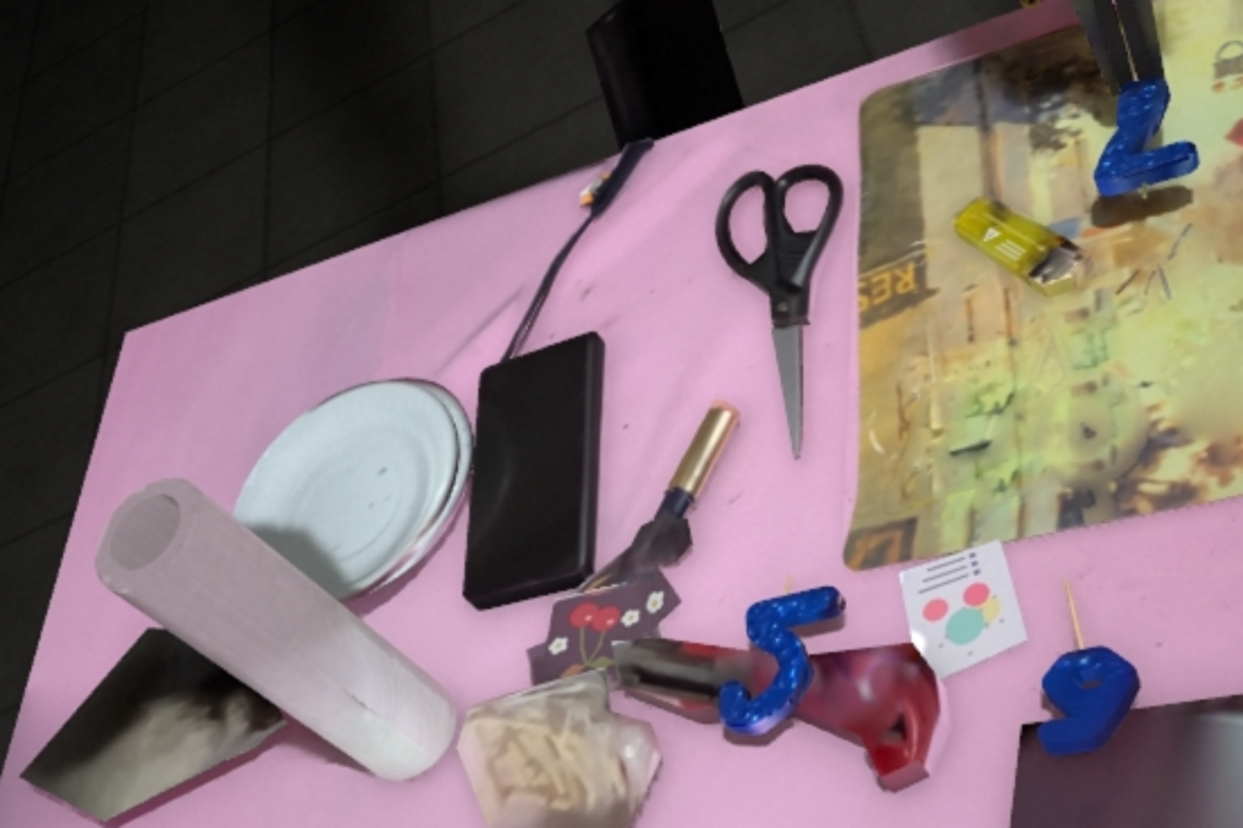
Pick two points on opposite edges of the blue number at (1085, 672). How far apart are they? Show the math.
Real size ≈ 3.6 cm
Opposite edges: (1051, 666), (1141, 684)
Size in pixels = √((1141 − 1051)² + (684 − 666)²) = 92 px
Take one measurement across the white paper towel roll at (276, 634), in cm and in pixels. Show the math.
Real size ≈ 5.8 cm
Opposite edges: (243, 683), (313, 582)
Size in pixels = √((313 − 243)² + (683 − 582)²) = 123 px
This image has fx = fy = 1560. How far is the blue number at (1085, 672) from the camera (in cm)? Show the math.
Depth = focal length × real size / size in pixels = 1560 × 3.6 / 92 = 61.0 cm
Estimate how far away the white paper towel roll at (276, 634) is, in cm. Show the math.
Depth = focal length × real size / size in pixels = 1560 × 5.8 / 123 = 73.6 cm
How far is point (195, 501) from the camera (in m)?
0.673
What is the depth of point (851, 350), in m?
0.814
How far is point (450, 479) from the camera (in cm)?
87.1
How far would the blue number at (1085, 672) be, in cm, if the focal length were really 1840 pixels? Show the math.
Depth = focal length × real size / size in pixels = 1840 × 3.6 / 92 = 72.0 cm
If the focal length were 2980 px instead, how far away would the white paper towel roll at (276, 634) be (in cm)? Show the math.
Depth = focal length × real size / size in pixels = 2980 × 5.8 / 123 = 140.5 cm
